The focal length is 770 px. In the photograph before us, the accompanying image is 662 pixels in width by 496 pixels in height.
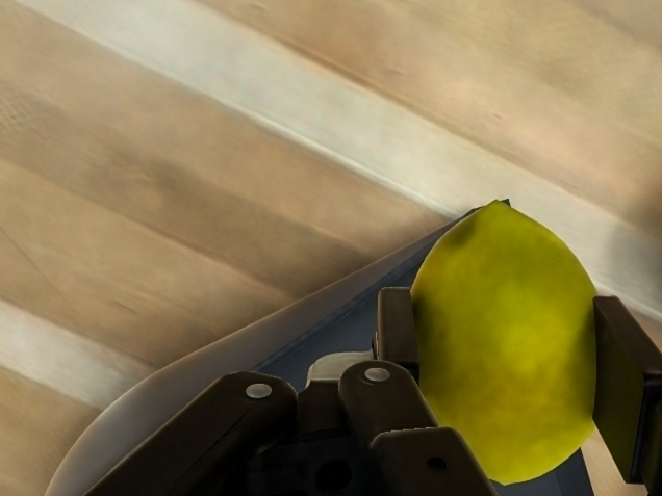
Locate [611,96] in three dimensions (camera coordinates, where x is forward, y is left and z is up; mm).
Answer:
(249, -91, 49)

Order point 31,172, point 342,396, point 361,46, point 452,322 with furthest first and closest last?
point 31,172, point 361,46, point 452,322, point 342,396

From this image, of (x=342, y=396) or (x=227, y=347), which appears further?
(x=227, y=347)

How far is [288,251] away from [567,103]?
10.7 centimetres

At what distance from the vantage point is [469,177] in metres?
0.262

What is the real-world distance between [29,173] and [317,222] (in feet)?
0.337

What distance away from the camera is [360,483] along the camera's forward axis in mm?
121

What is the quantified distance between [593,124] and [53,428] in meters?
0.234

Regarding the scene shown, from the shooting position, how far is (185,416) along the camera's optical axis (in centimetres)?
11.0

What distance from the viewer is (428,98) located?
0.254 m

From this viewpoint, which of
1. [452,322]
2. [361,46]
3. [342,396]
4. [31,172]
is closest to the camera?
[342,396]

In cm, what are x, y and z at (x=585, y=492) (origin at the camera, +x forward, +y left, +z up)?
(30.0, -9.9, -9.5)

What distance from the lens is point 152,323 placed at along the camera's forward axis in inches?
11.43

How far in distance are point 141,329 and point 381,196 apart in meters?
0.104

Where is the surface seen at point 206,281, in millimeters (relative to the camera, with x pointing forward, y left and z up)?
(283, 45, -12)

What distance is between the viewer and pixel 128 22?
9.94 inches

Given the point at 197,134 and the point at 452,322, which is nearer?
the point at 452,322

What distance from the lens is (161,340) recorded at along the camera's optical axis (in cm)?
29.2

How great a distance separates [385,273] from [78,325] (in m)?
0.123

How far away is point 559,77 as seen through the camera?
0.248m

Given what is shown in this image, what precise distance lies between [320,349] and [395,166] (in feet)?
0.243

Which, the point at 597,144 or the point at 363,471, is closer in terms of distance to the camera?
the point at 363,471

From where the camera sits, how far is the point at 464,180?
262 mm
